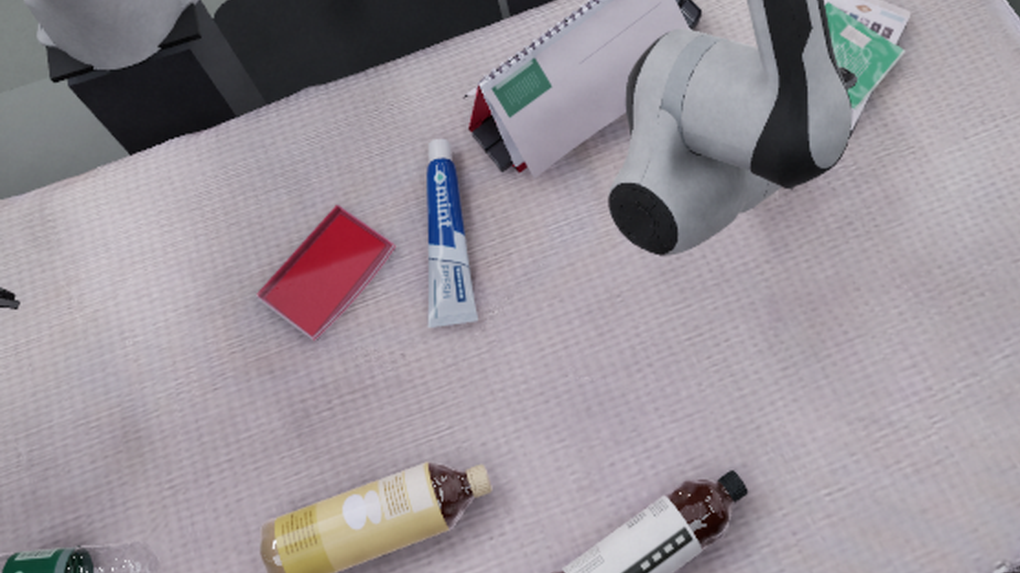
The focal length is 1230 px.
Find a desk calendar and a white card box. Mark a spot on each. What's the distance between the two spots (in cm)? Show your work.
Desk calendar: pixel (561, 97), depth ≈ 120.2 cm
White card box: pixel (878, 10), depth ≈ 130.8 cm
Gap across the image ≈ 35.0 cm
Depth gap = 130.8 − 120.2 = 10.6 cm
Distance = √(gap across the image² + depth gap²) = √(35.0² + 10.6²) = 36.6 cm
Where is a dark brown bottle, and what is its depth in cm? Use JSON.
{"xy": [683, 518], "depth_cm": 104.3}
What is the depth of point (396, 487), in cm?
107.2
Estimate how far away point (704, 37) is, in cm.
98.6
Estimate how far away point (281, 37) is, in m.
2.055
